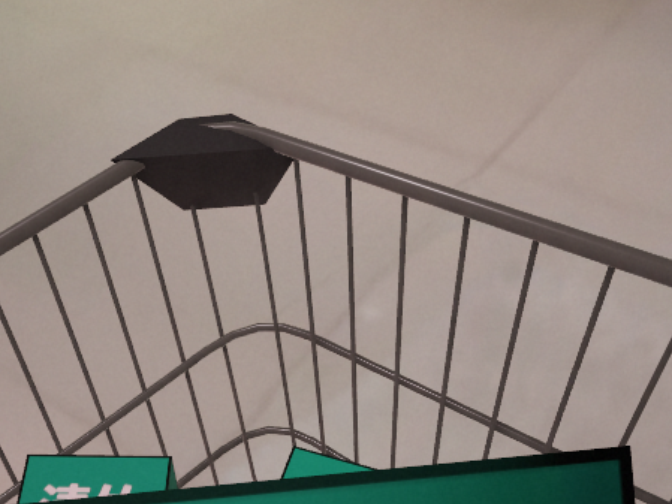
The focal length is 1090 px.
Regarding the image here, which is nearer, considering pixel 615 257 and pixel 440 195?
pixel 615 257

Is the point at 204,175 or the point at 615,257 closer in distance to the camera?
the point at 615,257

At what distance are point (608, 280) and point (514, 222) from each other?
0.123 ft

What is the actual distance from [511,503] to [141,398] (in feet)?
1.522

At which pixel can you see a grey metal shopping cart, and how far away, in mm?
[241, 172], 476 mm

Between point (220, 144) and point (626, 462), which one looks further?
point (220, 144)

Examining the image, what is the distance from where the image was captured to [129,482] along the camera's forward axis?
0.388m

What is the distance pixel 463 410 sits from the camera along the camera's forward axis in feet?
1.569

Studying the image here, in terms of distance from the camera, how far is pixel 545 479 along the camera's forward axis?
0.075 m

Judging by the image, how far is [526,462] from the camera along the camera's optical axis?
75 mm

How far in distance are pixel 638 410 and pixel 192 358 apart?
0.753 ft

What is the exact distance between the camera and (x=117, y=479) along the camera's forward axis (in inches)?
15.30

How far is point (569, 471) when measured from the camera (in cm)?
7.5

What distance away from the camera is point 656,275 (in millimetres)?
349

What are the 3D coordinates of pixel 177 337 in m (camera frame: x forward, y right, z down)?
(0.528, -0.077, 0.041)

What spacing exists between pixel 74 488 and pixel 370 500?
1.094ft

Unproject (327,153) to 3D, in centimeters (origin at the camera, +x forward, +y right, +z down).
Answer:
(43.9, -0.4, -4.0)

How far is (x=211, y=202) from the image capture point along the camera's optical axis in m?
0.499
